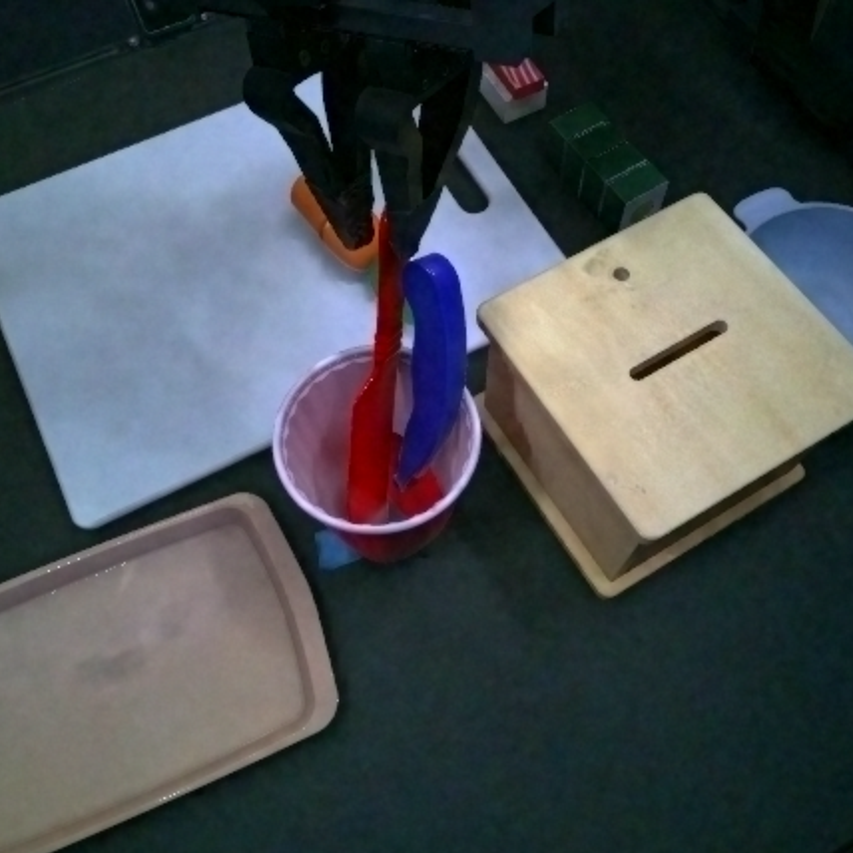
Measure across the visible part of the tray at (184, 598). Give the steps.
True span ~ 15.2 cm
Edge pixels: (51, 562), (153, 808)
Span in pixels = sqrt((153 - 51)**2 + (808 - 562)**2) = 266 px
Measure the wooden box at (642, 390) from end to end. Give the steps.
True span ~ 18.3 cm
Edge pixels: (516, 479), (794, 285)
Span in pixels = sqrt((794 - 516)**2 + (479 - 285)**2) = 339 px
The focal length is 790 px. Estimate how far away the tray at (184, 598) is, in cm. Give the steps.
Distance = focal length * true span / span in pixels = 790 * 15.2 / 266 = 45.1 cm
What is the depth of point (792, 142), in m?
0.587
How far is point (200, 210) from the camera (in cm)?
56.2
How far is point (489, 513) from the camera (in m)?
0.476
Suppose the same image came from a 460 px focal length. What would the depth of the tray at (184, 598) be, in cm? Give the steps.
Distance = focal length * true span / span in pixels = 460 * 15.2 / 266 = 26.3 cm
